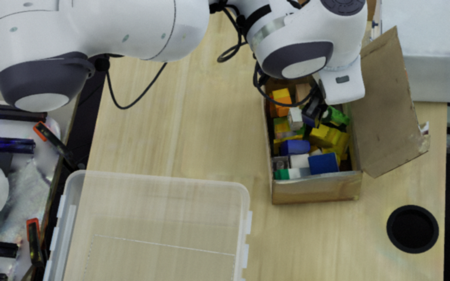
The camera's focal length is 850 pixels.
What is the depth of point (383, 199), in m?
1.57
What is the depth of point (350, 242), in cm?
153.8
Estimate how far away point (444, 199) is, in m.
1.57
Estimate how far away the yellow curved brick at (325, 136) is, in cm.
157.2
